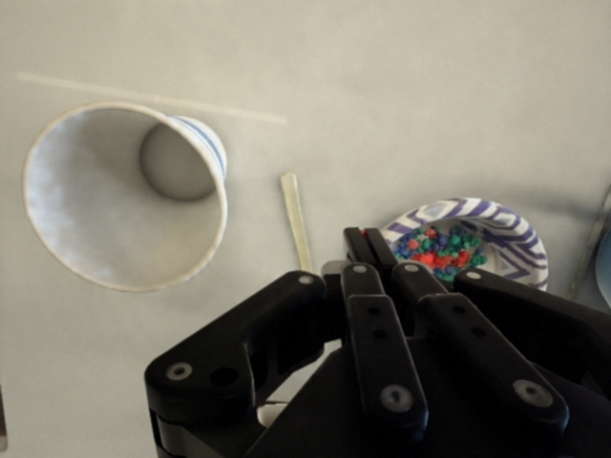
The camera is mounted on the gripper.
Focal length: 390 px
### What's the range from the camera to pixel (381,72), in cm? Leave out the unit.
26.7

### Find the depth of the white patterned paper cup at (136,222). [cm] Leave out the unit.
23.6

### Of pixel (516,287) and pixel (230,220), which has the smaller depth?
pixel (516,287)

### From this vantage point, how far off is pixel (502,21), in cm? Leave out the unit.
26.1

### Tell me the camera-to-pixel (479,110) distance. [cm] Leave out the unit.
28.0

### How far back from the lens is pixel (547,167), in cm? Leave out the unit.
29.8

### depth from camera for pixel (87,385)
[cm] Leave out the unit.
34.0

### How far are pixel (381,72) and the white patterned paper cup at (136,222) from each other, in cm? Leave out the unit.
18.9

